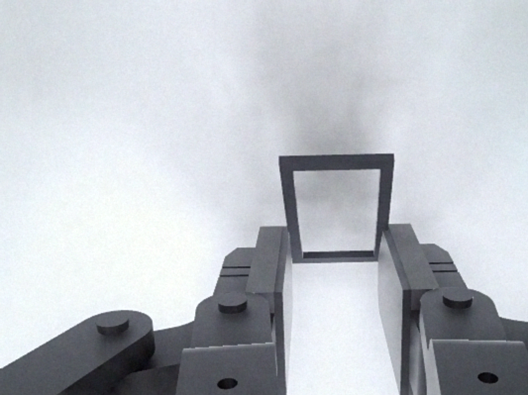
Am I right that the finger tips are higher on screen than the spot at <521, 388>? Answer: yes
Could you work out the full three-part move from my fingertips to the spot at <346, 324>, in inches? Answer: right: 0.1 inches / down: 0.9 inches / forward: 0.8 inches
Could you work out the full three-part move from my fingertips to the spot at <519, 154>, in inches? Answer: right: 1.8 inches / up: 0.8 inches / forward: 1.1 inches
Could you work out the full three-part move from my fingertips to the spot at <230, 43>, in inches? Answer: left: 1.0 inches / up: 1.9 inches / forward: 1.2 inches
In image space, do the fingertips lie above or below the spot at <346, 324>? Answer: above
